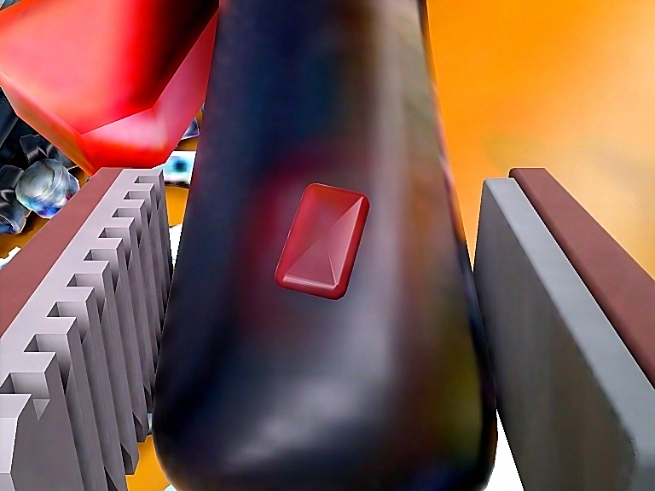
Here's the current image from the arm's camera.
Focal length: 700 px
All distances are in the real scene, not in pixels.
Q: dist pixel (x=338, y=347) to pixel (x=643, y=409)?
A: roughly 2.9 cm
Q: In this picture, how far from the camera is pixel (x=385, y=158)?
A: roughly 7.3 cm
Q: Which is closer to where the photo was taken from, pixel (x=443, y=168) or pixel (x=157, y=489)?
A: pixel (x=443, y=168)
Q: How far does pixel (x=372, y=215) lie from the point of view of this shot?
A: roughly 7.0 cm
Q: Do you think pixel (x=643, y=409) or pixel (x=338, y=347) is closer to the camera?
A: pixel (x=643, y=409)
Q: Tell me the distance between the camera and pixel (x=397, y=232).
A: roughly 6.9 cm
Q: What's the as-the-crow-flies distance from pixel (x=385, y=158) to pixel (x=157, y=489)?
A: roughly 14.5 cm
